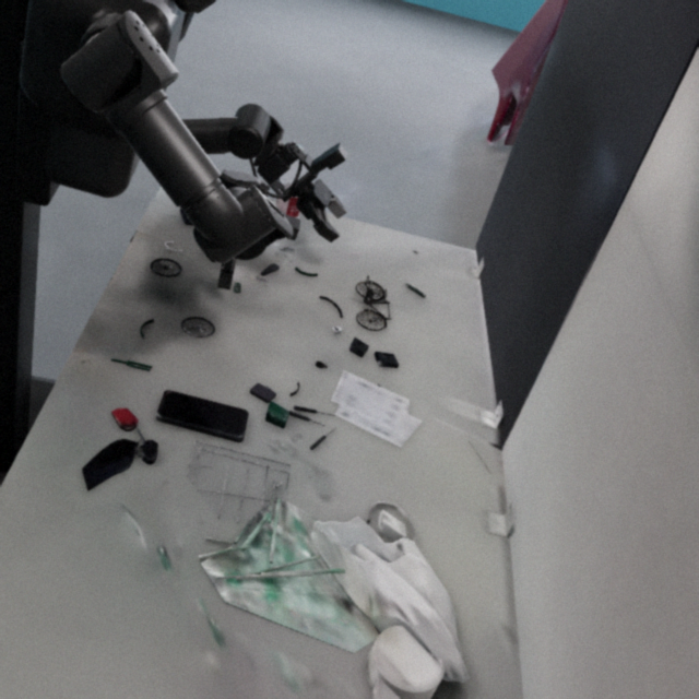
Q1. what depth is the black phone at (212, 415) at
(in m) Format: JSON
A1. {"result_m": 1.55}

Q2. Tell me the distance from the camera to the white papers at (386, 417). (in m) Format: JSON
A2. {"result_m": 1.68}

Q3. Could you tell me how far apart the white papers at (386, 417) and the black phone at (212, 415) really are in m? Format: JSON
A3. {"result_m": 0.34}

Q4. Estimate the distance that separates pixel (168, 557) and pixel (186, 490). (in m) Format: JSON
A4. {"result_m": 0.14}

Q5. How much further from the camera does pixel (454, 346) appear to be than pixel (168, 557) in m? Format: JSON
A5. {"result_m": 0.65}

